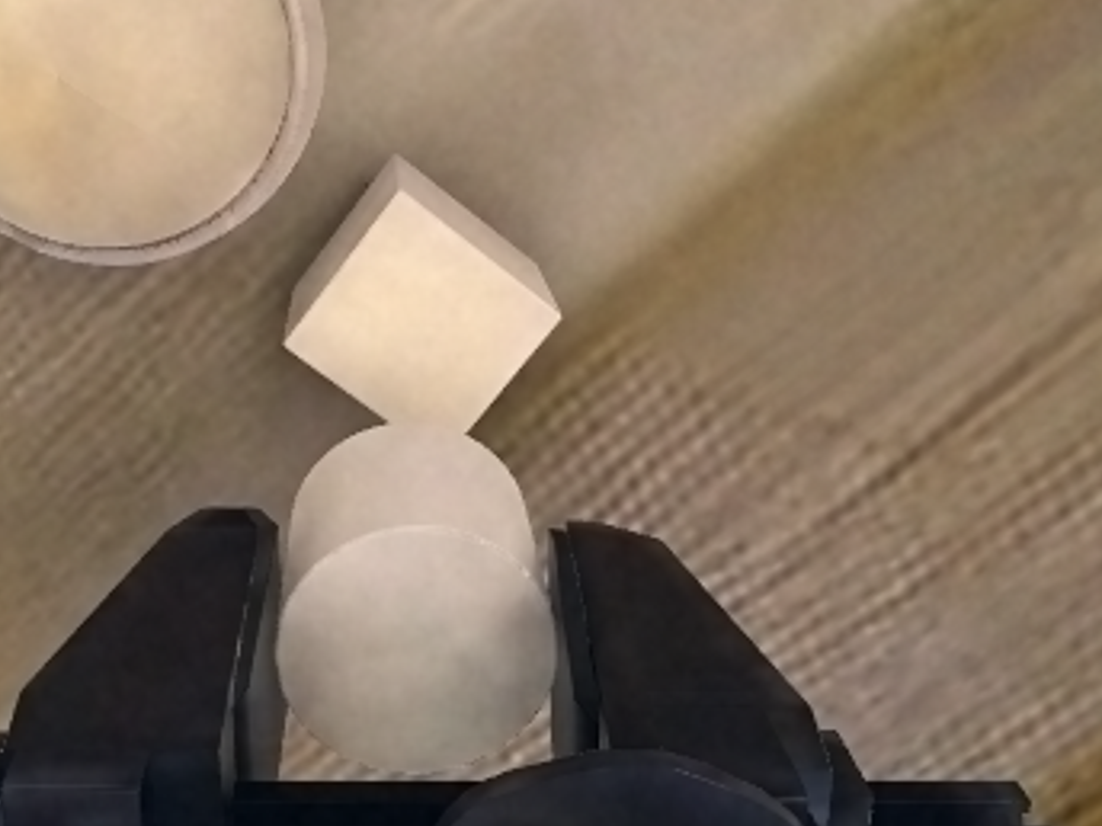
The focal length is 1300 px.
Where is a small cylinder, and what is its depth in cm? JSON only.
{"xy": [414, 507], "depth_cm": 13.0}
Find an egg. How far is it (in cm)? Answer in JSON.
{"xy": [129, 123], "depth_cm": 13.0}
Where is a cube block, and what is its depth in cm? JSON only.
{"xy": [405, 315], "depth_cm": 18.6}
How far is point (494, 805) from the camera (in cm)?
8.7
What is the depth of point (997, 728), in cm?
25.1
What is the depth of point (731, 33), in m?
0.20
